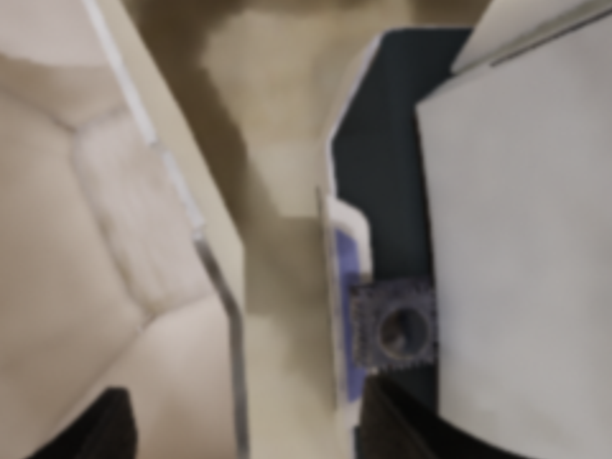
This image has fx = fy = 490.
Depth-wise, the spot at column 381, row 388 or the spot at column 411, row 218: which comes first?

spot at column 381, row 388

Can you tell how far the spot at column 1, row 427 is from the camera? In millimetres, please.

214

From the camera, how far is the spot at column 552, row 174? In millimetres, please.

234

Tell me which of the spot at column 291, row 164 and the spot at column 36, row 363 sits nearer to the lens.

spot at column 36, row 363

